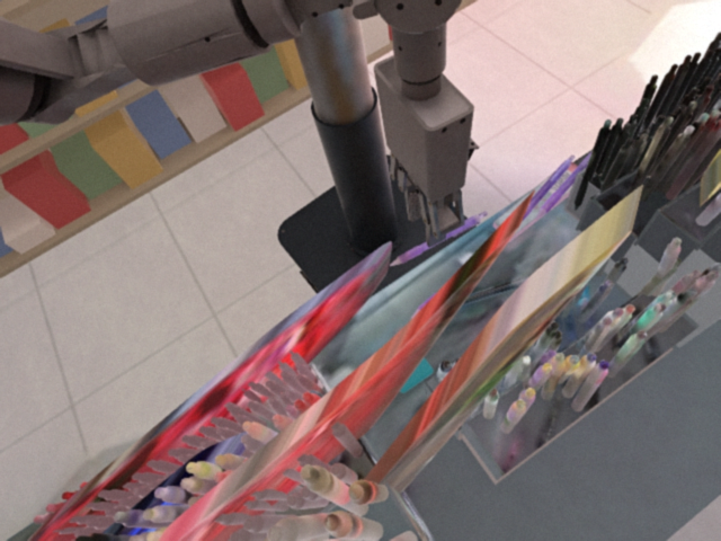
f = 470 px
What's the depth to pixel (112, 514)? Measure in mm.
395
What's the depth to the purple pen seen at (563, 188)? Measure in mm.
593
What's the depth to pixel (216, 56)? Measure in mm.
293
What's the depth to pixel (471, 224)? Measure in mm.
606
